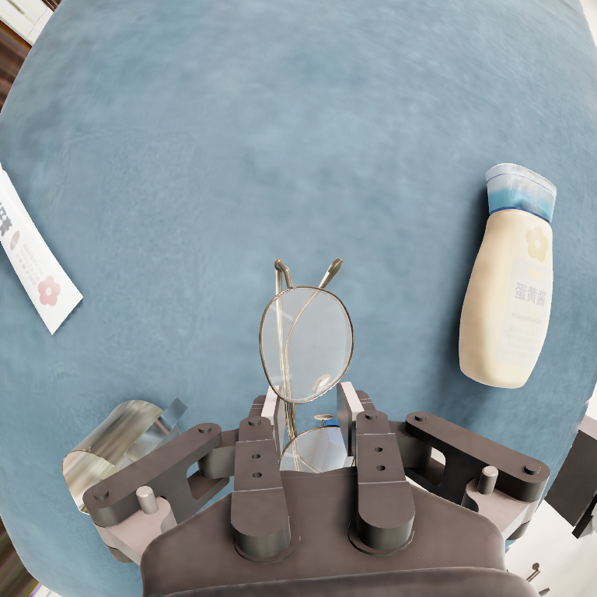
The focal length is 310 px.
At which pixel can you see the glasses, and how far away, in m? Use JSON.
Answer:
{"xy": [319, 325], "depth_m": 0.138}

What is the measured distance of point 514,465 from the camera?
2.52 inches

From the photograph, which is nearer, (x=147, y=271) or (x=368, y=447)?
(x=368, y=447)

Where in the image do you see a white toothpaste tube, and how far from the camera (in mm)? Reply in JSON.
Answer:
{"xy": [38, 281], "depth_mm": 190}

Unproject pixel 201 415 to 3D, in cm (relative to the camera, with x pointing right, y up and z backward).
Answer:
(-7.2, -8.7, -21.2)

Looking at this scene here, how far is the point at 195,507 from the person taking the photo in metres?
0.09

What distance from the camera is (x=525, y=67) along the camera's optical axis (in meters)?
0.19

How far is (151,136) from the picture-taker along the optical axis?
0.19m

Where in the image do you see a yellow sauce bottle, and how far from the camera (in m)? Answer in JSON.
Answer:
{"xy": [500, 331], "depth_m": 0.166}

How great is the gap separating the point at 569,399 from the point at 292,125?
0.36m

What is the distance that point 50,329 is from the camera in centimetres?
20.2

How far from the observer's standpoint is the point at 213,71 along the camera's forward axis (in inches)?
7.47

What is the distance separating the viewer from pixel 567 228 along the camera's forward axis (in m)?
0.21

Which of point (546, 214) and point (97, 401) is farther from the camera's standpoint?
point (97, 401)

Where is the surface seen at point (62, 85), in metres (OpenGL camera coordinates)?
(-0.227, 0.204, -0.184)

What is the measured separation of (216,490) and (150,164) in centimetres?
21.2

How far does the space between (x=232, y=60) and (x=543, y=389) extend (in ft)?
1.29

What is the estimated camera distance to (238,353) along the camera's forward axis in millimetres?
208

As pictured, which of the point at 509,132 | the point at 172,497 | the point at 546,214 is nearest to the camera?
the point at 172,497

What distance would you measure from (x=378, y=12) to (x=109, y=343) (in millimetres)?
364
